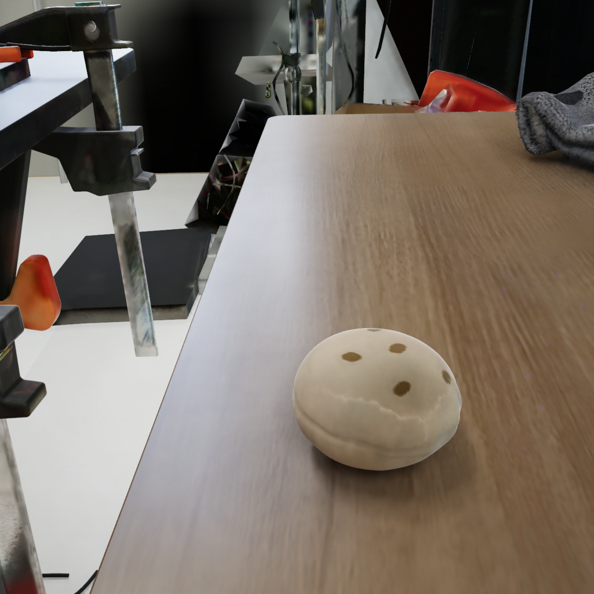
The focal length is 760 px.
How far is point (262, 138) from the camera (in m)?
0.639
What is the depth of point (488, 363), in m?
0.281
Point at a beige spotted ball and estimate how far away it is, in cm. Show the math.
Position in the image: (361, 402)
Opposite edges: (293, 387), (460, 411)
Size in pixels = √((460 - 293)² + (411 - 387)²) = 169 px
True size ≈ 4.7 cm
Distance = focal length · true size / size in pixels = 760 · 4.7 / 169 = 21.1 cm
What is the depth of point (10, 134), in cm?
37.4
